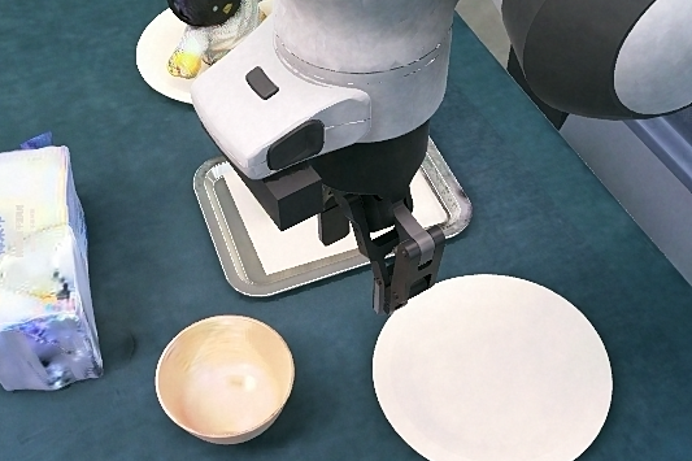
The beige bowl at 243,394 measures 4.5 in across.
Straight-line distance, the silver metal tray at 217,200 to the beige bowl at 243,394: 9.4 in.
